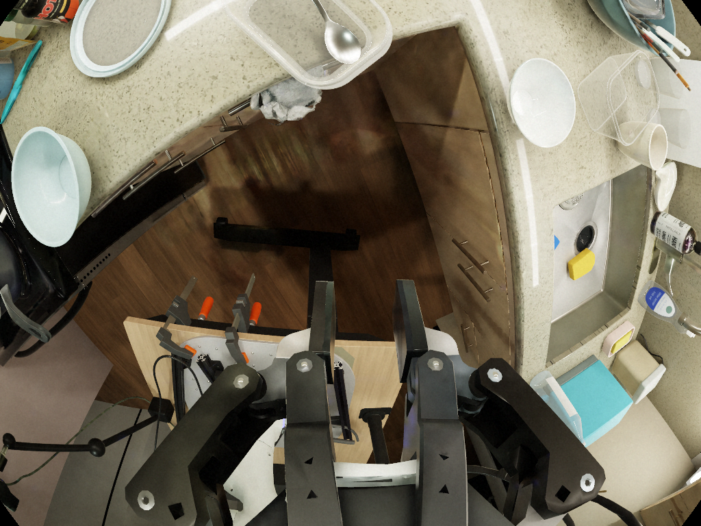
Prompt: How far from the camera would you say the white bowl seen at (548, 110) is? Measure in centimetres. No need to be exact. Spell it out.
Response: Thirty-three centimetres.

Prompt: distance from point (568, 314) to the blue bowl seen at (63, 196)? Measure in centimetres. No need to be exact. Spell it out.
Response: One hundred thirty-four centimetres.

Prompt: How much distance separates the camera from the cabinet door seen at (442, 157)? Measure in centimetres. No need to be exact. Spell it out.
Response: Seventy-two centimetres.

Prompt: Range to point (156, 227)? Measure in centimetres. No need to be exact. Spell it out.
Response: One hundred twenty-one centimetres.

